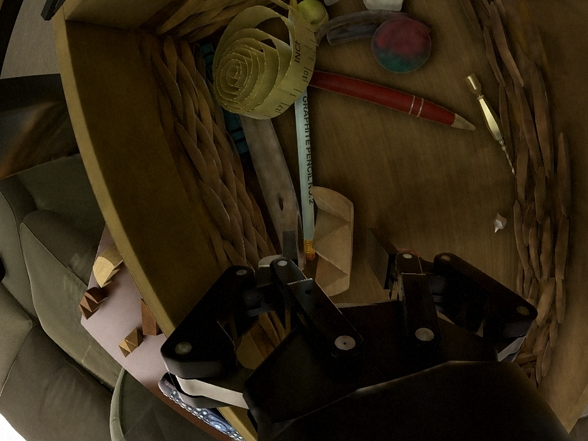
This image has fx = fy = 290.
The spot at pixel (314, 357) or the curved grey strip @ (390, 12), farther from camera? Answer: curved grey strip @ (390, 12)
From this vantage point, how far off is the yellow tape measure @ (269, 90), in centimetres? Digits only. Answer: 13.6
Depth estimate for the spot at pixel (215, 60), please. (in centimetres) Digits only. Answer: 15.8
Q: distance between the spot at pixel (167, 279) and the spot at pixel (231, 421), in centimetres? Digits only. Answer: 8.6
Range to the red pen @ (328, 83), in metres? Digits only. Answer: 0.149
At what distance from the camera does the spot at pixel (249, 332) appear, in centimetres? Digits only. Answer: 15.8
